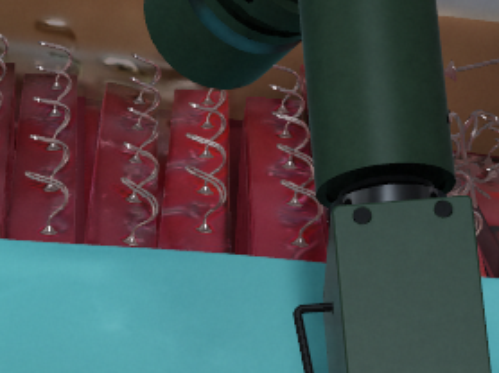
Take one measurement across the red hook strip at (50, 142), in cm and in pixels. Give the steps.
Real size ≈ 4.0 cm
Endpoints: (16, 141), (77, 143)
Size in pixels = √((77 − 16)² + (143 − 141)²) = 61 px
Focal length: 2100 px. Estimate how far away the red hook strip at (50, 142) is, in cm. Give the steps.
Depth = focal length × real size / size in pixels = 2100 × 4.0 / 61 = 137.7 cm
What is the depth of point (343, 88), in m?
0.65
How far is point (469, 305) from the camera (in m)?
0.59
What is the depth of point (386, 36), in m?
0.65
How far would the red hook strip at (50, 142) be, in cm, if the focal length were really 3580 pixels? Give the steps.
Depth = focal length × real size / size in pixels = 3580 × 4.0 / 61 = 234.8 cm
